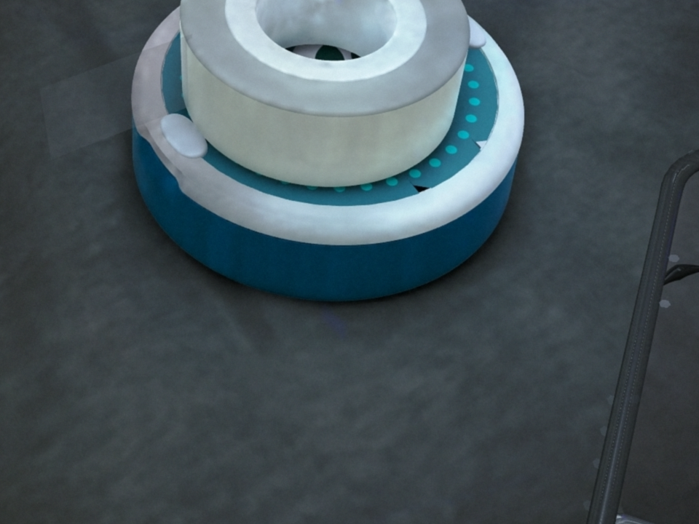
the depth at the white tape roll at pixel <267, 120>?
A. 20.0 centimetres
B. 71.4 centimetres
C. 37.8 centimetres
A
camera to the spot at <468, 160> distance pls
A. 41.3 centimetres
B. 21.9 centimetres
B
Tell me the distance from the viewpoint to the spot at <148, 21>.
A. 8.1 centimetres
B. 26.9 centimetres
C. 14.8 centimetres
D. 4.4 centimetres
B
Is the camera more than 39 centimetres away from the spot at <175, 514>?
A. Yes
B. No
B
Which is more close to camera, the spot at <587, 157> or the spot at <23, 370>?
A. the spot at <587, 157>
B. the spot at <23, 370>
B
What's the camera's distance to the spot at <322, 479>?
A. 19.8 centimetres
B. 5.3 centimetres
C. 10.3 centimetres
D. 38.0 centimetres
A
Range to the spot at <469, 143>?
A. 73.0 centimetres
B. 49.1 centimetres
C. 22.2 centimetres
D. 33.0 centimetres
C
